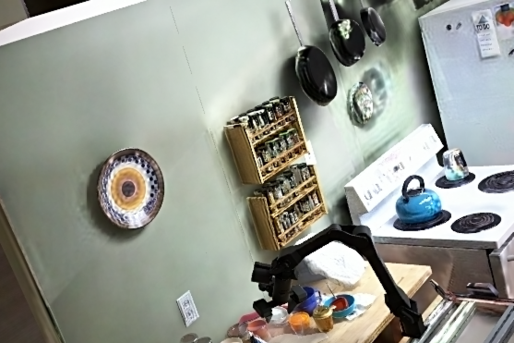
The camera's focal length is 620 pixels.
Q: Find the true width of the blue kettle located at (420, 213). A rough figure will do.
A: About 0.2 m.
